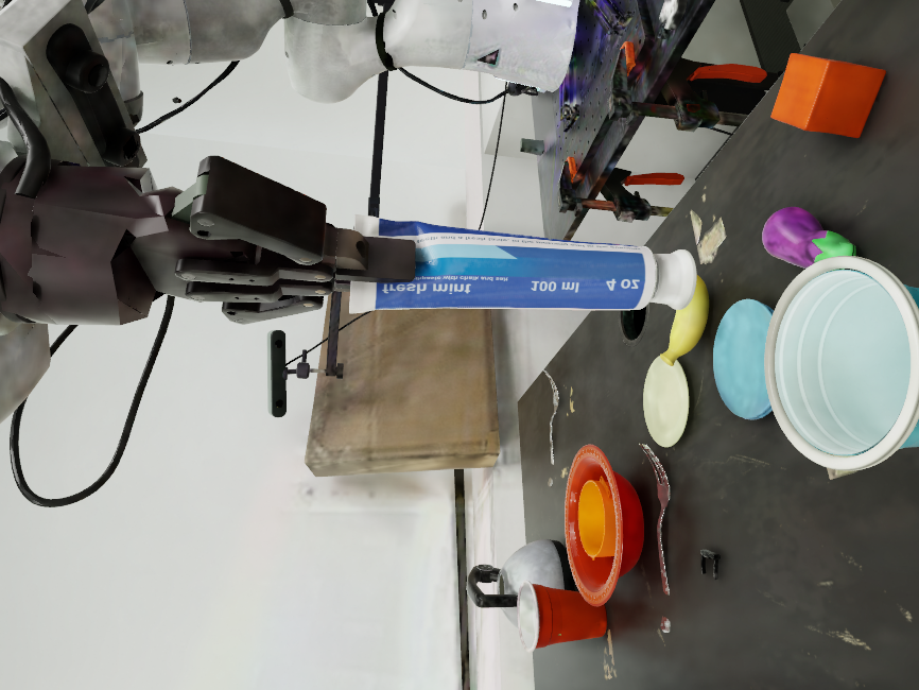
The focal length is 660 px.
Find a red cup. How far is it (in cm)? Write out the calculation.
Pixel: (571, 610)
Edges: (517, 616), (606, 616)
Span in the image = 606 - 517 = 89 px
Real span ≈ 11.4 cm
Distance = focal length * real span / span in the image = 660 * 11.4 / 89 = 84.5 cm
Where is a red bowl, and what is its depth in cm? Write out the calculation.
Pixel: (629, 523)
Edges: (604, 454), (604, 603)
Span in the image = 603 - 454 = 149 px
Real span ≈ 15.6 cm
Distance = focal length * real span / span in the image = 660 * 15.6 / 149 = 69.1 cm
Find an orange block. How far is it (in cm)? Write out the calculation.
Pixel: (820, 104)
Edges: (820, 132), (835, 60)
Span in the image = sqrt((835 - 820)^2 + (132 - 60)^2) = 74 px
Real span ≈ 4.8 cm
Distance = focal length * real span / span in the image = 660 * 4.8 / 74 = 42.8 cm
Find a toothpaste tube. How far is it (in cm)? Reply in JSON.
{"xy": [611, 278], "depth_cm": 33.2}
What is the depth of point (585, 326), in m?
0.969
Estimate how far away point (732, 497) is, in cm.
58.5
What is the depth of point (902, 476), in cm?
41.4
